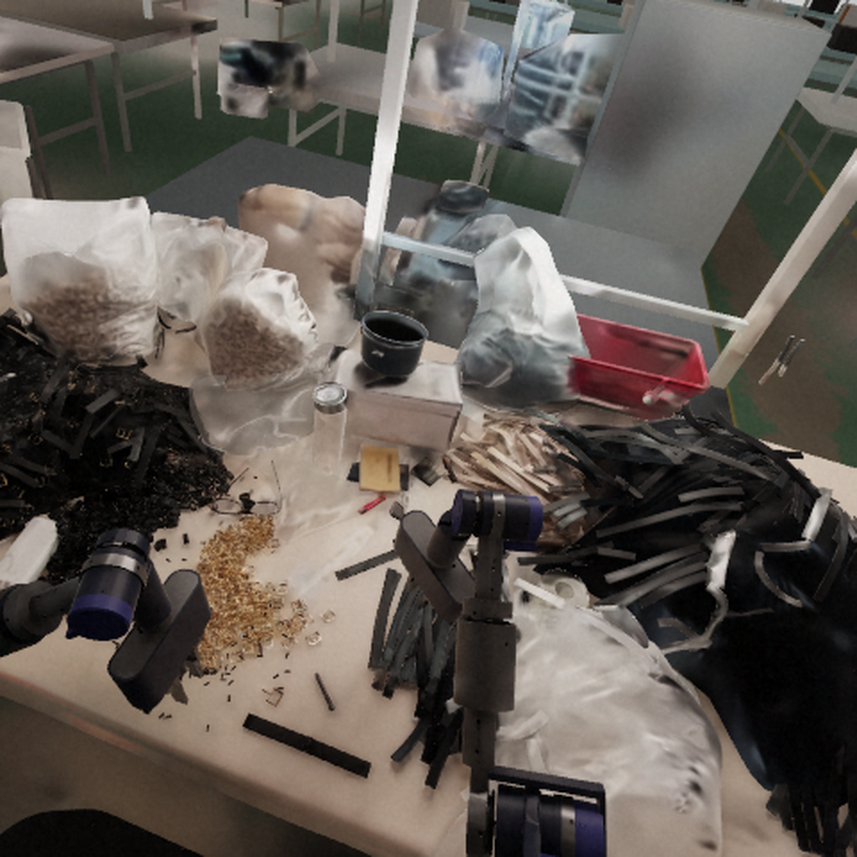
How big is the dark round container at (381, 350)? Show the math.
True size: about 14.0 cm
Edge pixels: (362, 334), (421, 354)
Apparent size = sqrt((421 - 362)^2 + (354 - 334)^2) = 62 px
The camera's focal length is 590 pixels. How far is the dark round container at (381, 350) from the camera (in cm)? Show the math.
Distance = focal length * true size / apparent size = 590 * 14.0 / 62 = 133.2 cm
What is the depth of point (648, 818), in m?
0.817
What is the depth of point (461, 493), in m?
0.734
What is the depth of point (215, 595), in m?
1.048
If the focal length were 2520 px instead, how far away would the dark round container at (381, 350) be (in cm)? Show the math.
Distance = focal length * true size / apparent size = 2520 * 14.0 / 62 = 569.0 cm
